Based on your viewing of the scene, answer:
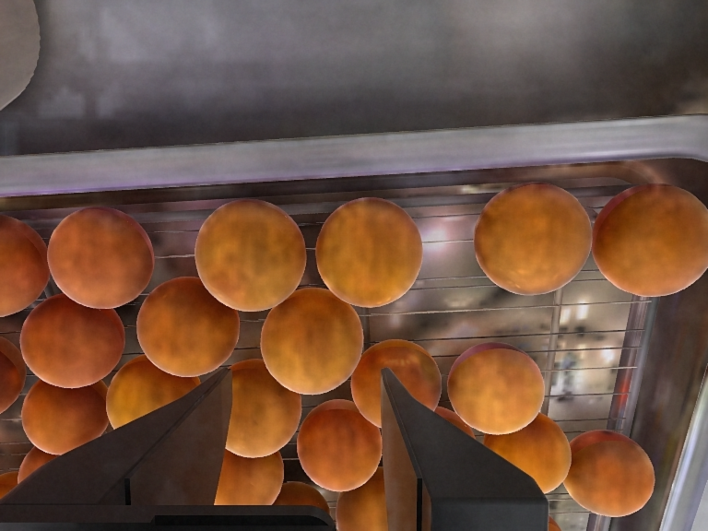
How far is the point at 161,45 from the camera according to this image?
194 mm

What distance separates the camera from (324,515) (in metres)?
0.089

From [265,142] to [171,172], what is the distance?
0.108ft

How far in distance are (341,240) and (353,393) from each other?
0.070 m

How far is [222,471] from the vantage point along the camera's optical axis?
225 mm

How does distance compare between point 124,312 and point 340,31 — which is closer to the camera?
point 340,31

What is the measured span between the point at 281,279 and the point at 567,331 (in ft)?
0.443

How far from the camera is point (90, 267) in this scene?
6.98 inches

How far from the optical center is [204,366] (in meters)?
0.195

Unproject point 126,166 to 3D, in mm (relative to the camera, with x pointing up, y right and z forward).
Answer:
(32, -72, 171)

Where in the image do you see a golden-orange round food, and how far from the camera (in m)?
(329,346), 0.188 m

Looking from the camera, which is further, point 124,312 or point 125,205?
point 124,312

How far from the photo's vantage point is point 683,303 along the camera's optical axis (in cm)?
21.5

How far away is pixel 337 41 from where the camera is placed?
19.3 centimetres

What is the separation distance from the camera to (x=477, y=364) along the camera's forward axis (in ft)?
0.685

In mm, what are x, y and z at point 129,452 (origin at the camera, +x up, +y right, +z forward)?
(-38, -46, 110)

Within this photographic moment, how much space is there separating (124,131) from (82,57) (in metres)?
0.029
